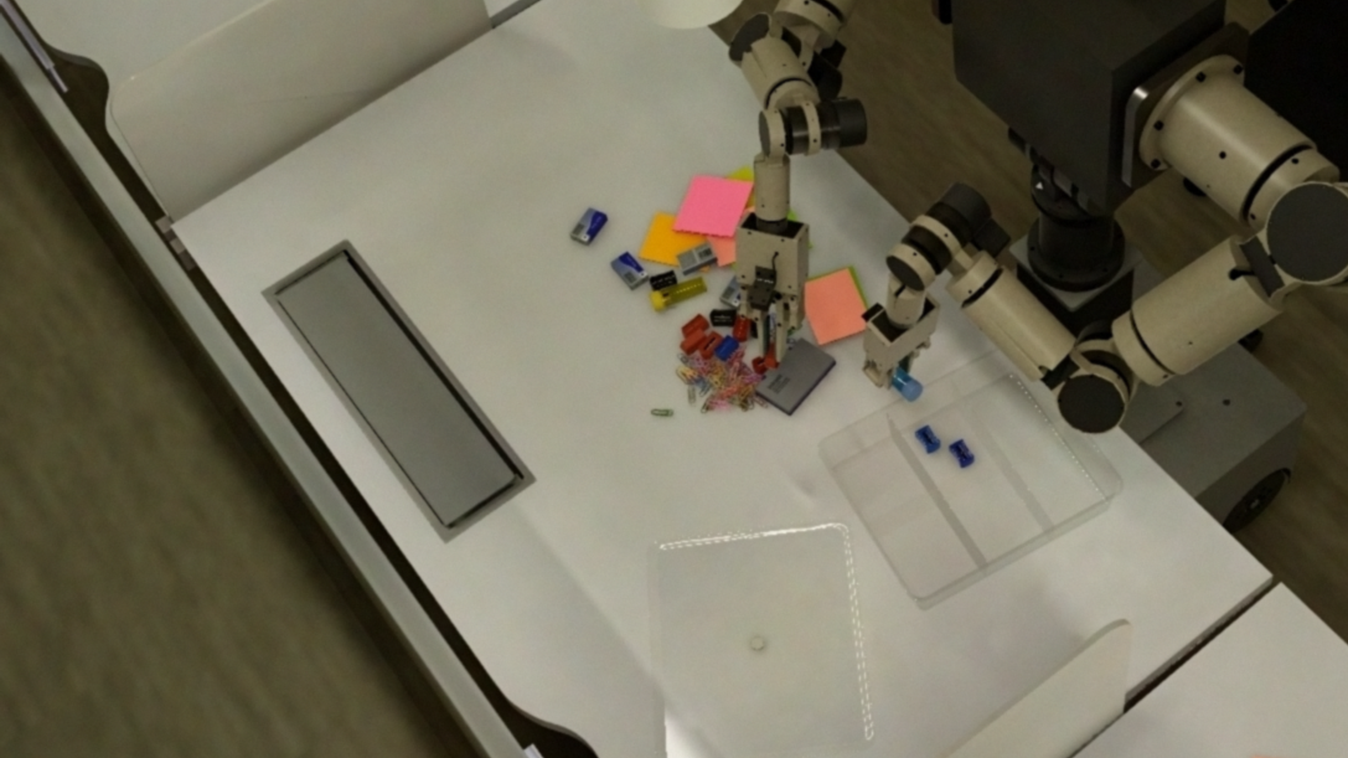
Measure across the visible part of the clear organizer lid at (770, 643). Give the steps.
Physical size: about 25.6 cm
Edges: (651, 657), (864, 633)
Apparent size = sqrt((864 - 651)^2 + (657 - 633)^2) = 214 px
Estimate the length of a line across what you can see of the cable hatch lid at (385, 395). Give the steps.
Physical size: about 10.7 cm
Edges: (361, 413), (427, 364)
Apparent size = sqrt((427 - 361)^2 + (413 - 364)^2) = 82 px
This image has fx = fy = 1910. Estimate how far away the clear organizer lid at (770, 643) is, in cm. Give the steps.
Depth = focal length * physical size / apparent size = 1910 * 25.6 / 214 = 228.5 cm
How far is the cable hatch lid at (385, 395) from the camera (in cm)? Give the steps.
Depth = focal length * physical size / apparent size = 1910 * 10.7 / 82 = 249.2 cm
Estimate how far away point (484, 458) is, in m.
2.47
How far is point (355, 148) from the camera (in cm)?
279.3
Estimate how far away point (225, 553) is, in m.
3.35
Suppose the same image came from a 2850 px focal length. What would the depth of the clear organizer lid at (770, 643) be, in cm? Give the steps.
Depth = focal length * physical size / apparent size = 2850 * 25.6 / 214 = 340.9 cm
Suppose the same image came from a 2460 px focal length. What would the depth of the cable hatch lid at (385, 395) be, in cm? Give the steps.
Depth = focal length * physical size / apparent size = 2460 * 10.7 / 82 = 321.0 cm
